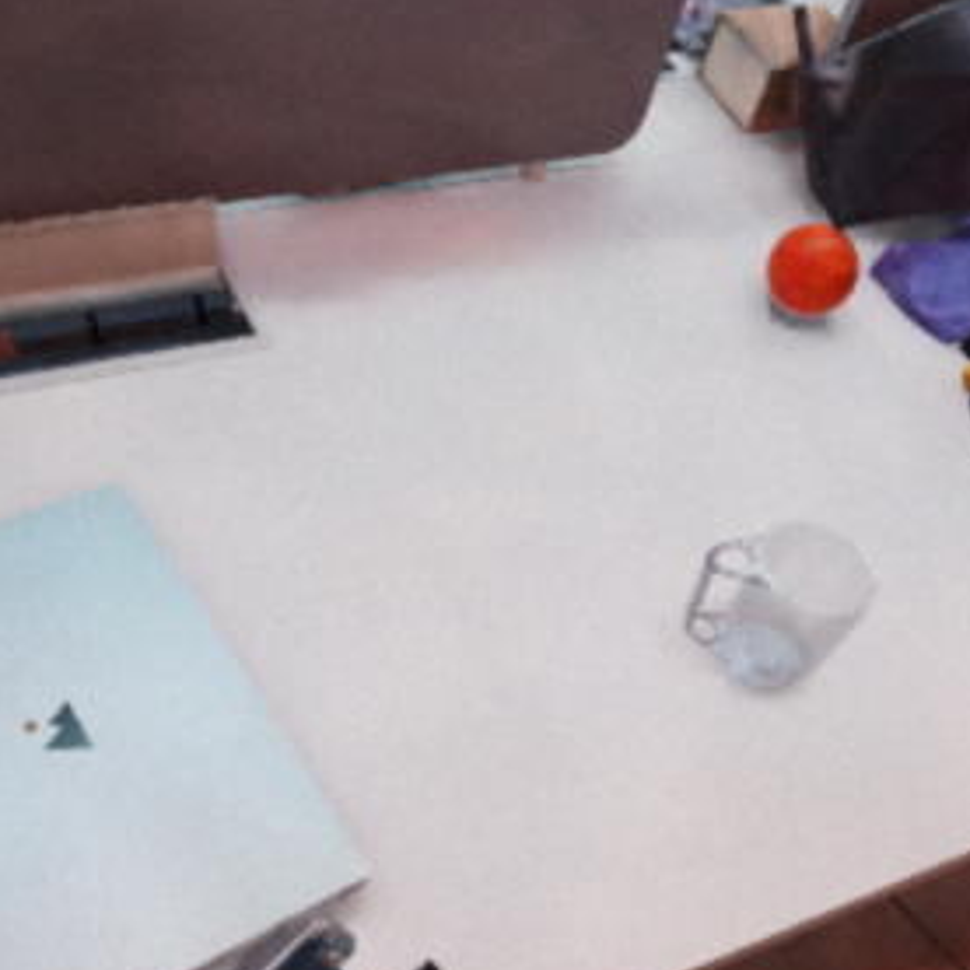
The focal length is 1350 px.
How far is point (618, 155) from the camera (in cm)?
127.7
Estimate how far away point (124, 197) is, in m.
1.050
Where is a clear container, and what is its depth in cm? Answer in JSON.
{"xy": [758, 642], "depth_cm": 86.7}
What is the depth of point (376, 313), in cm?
107.9
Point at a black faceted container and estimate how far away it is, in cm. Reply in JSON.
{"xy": [863, 138], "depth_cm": 122.0}
